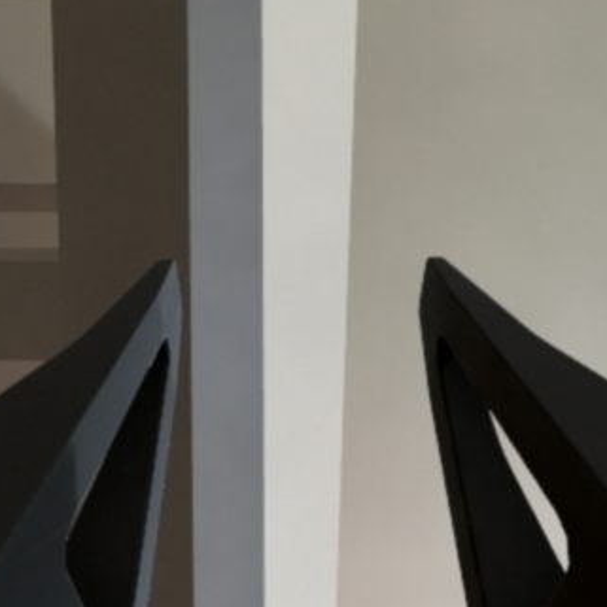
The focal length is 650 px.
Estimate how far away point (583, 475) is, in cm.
6.2
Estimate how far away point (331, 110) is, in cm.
11.7
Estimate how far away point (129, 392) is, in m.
0.088
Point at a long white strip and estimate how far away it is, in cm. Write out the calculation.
Position in the image: (316, 201)
Edge pixels: (263, 171), (351, 171)
Apparent size = 351 - 263 = 88 px
Actual size ~ 1.6 cm
Distance = focal length * actual size / apparent size = 650 * 1.6 / 88 = 11.8 cm
